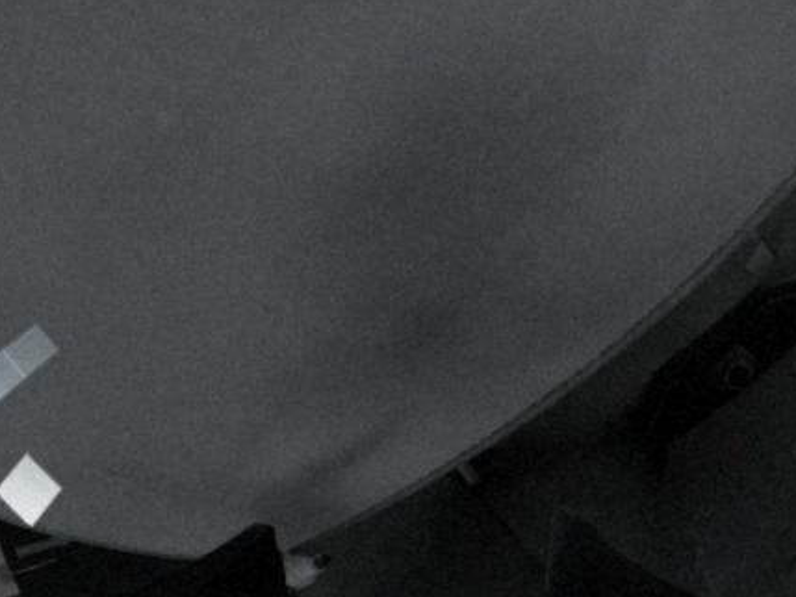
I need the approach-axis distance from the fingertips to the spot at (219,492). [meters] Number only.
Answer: 0.208
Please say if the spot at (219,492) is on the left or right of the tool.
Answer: left
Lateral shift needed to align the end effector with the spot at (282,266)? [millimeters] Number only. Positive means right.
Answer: -52
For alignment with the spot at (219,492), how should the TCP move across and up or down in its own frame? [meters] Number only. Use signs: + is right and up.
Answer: (-0.169, -0.119)
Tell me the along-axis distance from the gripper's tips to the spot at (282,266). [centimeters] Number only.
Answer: 7.3
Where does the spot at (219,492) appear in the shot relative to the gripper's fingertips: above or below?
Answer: above
